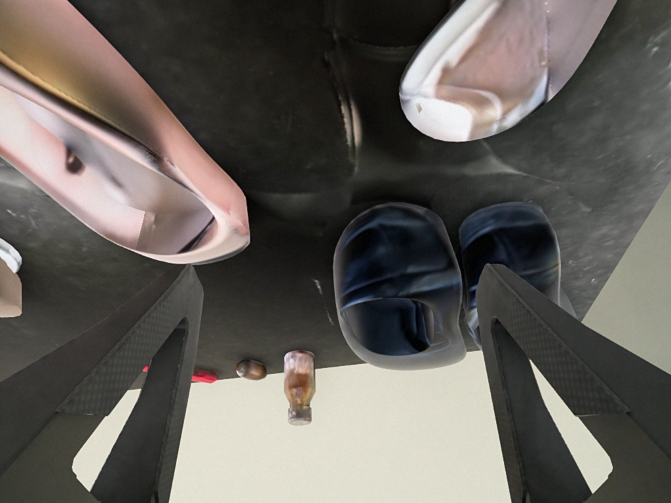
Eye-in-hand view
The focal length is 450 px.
quick q: the dark shoes at (x=416, y=317) farther from cam than the small bottle at (x=305, y=391)? Return a boolean. -> False
quick q: the point at (x=378, y=266) farther from cam than the point at (x=149, y=119)? Return a boolean. -> True
quick q: the point at (x=436, y=287) farther from cam than the point at (x=292, y=371)? Return a boolean. -> False
quick q: the point at (x=540, y=359) farther from cam than the point at (x=172, y=228)? Return a boolean. -> False
Camera-to-point at (x=533, y=408) range, in centimeters? No need to be exact. -> Close to 11 centimeters.
